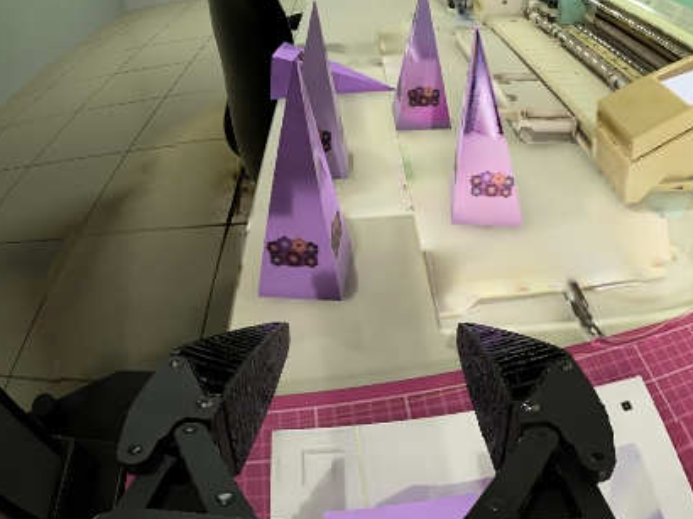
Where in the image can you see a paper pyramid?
[487,161]

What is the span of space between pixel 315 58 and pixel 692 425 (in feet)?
1.245

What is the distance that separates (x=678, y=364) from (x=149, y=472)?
11.46 inches

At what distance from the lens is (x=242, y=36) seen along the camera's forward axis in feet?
2.522

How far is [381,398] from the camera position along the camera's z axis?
0.253m

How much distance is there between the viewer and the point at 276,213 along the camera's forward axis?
28.0cm

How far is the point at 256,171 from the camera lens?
1023 millimetres

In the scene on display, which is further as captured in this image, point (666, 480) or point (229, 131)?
point (229, 131)

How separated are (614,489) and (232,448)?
0.621ft

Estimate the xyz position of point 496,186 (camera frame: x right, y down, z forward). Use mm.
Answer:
(111, -53, 331)

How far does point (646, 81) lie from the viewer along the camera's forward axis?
33.4 centimetres

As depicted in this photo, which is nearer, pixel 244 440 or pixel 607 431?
pixel 607 431

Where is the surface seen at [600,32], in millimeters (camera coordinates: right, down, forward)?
(379, -334, 569)

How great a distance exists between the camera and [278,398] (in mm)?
257

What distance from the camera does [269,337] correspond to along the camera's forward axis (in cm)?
15.5

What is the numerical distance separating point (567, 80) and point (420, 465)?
462 millimetres

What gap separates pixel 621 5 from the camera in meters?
0.486

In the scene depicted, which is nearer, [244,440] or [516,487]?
[516,487]
